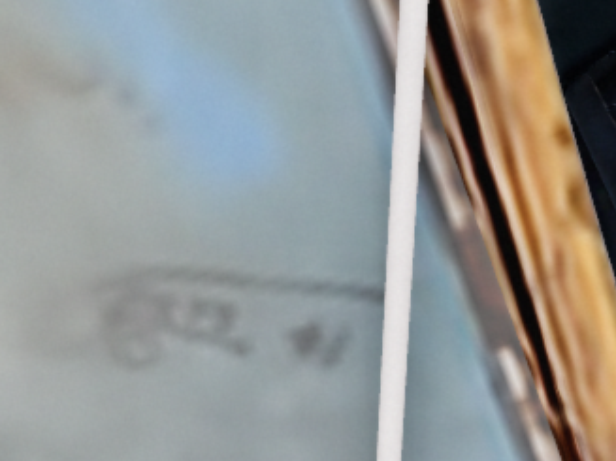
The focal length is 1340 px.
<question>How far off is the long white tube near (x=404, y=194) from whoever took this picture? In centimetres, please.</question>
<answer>Around 12.5 cm.</answer>
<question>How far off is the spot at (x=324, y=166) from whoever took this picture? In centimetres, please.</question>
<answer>Around 12.7 cm.</answer>
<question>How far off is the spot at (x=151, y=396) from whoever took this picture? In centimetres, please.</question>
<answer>Around 13.8 cm.</answer>
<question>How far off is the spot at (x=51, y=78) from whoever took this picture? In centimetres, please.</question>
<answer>Around 12.4 cm.</answer>
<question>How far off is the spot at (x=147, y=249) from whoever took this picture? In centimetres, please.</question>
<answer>Around 13.1 cm.</answer>
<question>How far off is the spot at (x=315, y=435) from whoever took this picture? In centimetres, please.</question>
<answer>Around 13.9 cm.</answer>
